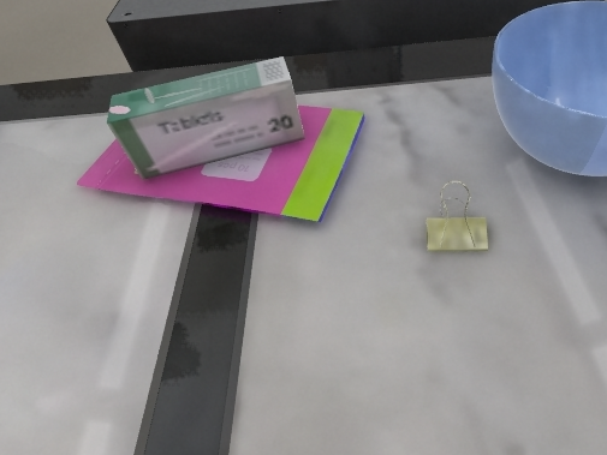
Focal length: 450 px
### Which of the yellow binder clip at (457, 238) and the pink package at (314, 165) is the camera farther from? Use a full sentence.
In this photo, of the yellow binder clip at (457, 238) and the pink package at (314, 165), the more distant one is the pink package.

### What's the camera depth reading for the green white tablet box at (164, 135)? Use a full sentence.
The green white tablet box at (164, 135) is at a depth of 34.5cm.

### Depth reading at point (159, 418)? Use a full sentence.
From where the picture was taken, point (159, 418) is about 25.6cm away.

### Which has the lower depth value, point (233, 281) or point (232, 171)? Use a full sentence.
Of point (233, 281) and point (232, 171), the shallower in depth is point (233, 281).

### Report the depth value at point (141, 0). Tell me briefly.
In this image, the depth of point (141, 0) is roughly 54.9cm.

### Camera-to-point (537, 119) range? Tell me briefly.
The estimated depth of point (537, 119) from the camera is 26.2cm.

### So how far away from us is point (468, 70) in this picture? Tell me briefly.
The photo places point (468, 70) at a depth of 41.3cm.

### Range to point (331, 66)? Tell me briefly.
The z-distance from the camera to point (331, 66) is 45.2cm.

